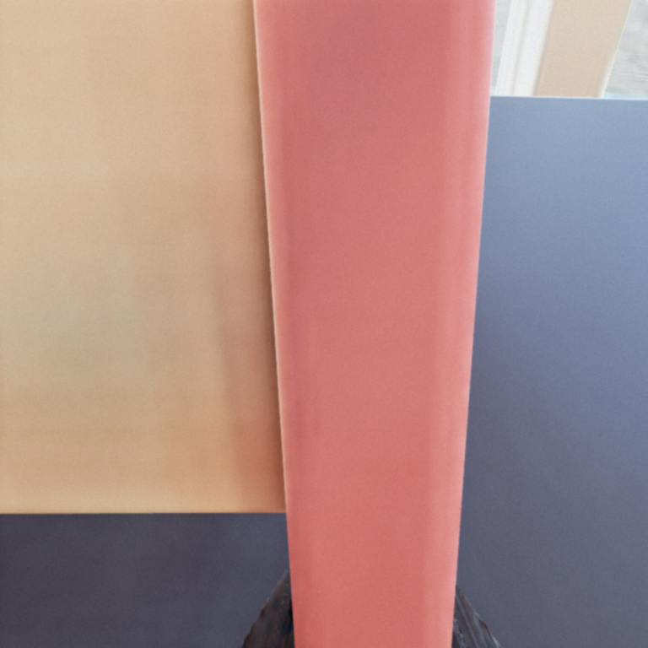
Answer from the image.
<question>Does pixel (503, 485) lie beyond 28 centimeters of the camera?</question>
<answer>no</answer>
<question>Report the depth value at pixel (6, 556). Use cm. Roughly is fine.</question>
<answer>16 centimeters</answer>
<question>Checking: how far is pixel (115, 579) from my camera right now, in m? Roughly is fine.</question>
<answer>0.16 meters</answer>
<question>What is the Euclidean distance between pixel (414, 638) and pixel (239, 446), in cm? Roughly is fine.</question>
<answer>2 centimeters</answer>
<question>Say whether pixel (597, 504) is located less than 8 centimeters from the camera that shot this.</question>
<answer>no</answer>
